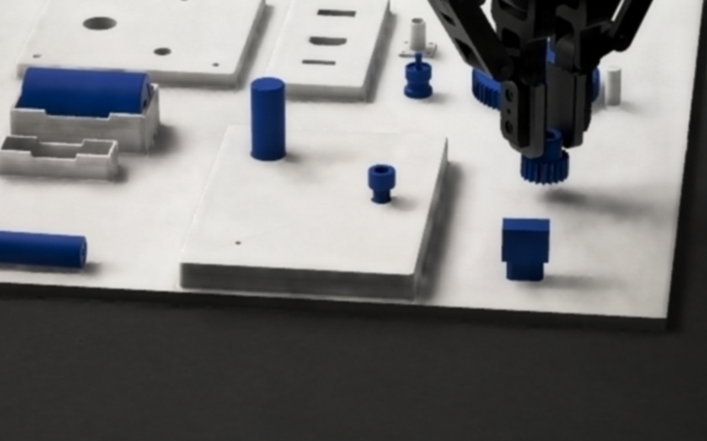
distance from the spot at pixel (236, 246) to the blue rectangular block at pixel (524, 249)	0.4 feet
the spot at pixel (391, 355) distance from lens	5.6 feet
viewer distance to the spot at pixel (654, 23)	6.6 feet
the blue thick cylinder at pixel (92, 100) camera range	6.1 feet
